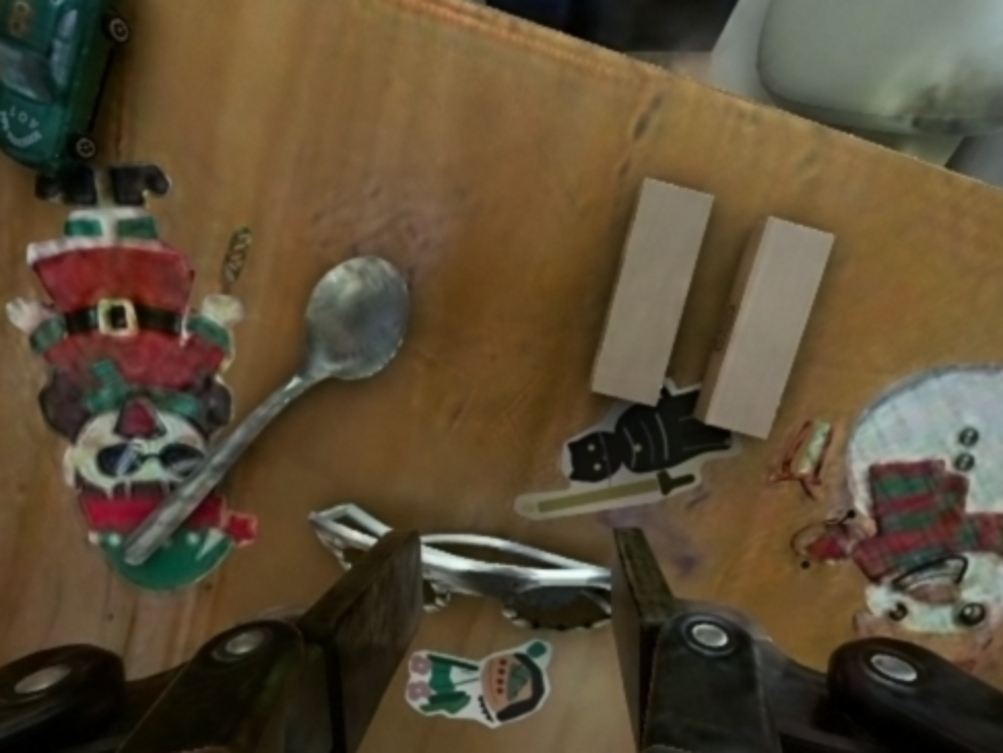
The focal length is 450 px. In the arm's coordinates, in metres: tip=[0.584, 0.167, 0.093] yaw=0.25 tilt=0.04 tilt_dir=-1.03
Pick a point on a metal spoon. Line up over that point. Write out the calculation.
Metal spoon: at (353, 339)
Going straight down, the gripper lands at: (533, 466)
Gap right in the picture ≈ -0.068 m
Gap up in the picture ≈ 0.050 m
Picture right, in the arm's axes = (cos(yaw), sin(yaw)) = (cos(0.25), sin(0.25)) = (0.969, 0.247)
Picture up, in the arm's axes = (-sin(yaw), cos(yaw)) = (-0.247, 0.969)
Move = gap right × picture right + gap up × picture up = -0.068 × (0.969, 0.247) + 0.050 × (-0.247, 0.969) = (-0.078, 0.032) m
Target = tip + move = (0.584, 0.167) + (-0.078, 0.032) = (0.506, 0.199) m
Distance to move = √((-0.078)² + 0.032²) = 0.084 m
Lined up already (within 0.02 m)? 0.084 ≥ 0.02, so no
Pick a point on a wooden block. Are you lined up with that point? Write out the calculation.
Wooden block: at (620, 370)
Going straight down, the gripper lands at: (533, 466)
Gap right in the picture ≈ 0.033 m
Gap up in the picture ≈ 0.039 m
Picture right, in the arm's axes = (cos(yaw), sin(yaw)) = (cos(0.25), sin(0.25)) = (0.969, 0.247)
Picture up, in the arm's axes = (-sin(yaw), cos(yaw)) = (-0.247, 0.969)
Move = gap right × picture right + gap up × picture up = 0.033 × (0.969, 0.247) + 0.039 × (-0.247, 0.969) = (0.022, 0.046) m
Target = tip + move = (0.584, 0.167) + (0.022, 0.046) = (0.606, 0.213) m
Distance to move = √(0.022² + 0.046²) = 0.051 m
Lined up (within 0.02 m)? 0.051 ≥ 0.02, so no
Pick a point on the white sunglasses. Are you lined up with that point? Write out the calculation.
White sunglasses: at (533, 605)
Going straight down, the gripper lands at: (533, 466)
Gap right in the picture ≈ 0.000 m
Gap up in the picture ≈ -0.048 m
Picture right, in the arm's axes = (cos(yaw), sin(yaw)) = (cos(0.25), sin(0.25)) = (0.969, 0.247)
Picture up, in the arm's axes = (-sin(yaw), cos(yaw)) = (-0.247, 0.969)
Move = gap right × picture right + gap up × picture up = 0.000 × (0.969, 0.247) + (-0.048) × (-0.247, 0.969) = (0.012, -0.047) m
Target = tip + move = (0.584, 0.167) + (0.012, -0.047) = (0.596, 0.120) m
Distance to move = √(0.012² + (-0.047)²) = 0.049 m
Lined up (within 0.02 m)? 0.049 ≥ 0.02, so no
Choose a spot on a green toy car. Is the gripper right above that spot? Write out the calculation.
Green toy car: at (54, 87)
Going straight down, the gripper lands at: (533, 466)
Gap right in the picture ≈ -0.154 m
Gap up in the picture ≈ 0.132 m
Picture right, in the arm's axes = (cos(yaw), sin(yaw)) = (cos(0.25), sin(0.25)) = (0.969, 0.247)
Picture up, in the arm's axes = (-sin(yaw), cos(yaw)) = (-0.247, 0.969)
Move = gap right × picture right + gap up × picture up = -0.154 × (0.969, 0.247) + 0.132 × (-0.247, 0.969) = (-0.182, 0.090) m
Target = tip + move = (0.584, 0.167) + (-0.182, 0.090) = (0.402, 0.257) m
Distance to move = √((-0.182)² + 0.090²) = 0.203 m
Lined up (within 0.02 m)? 0.203 ≥ 0.02, so no
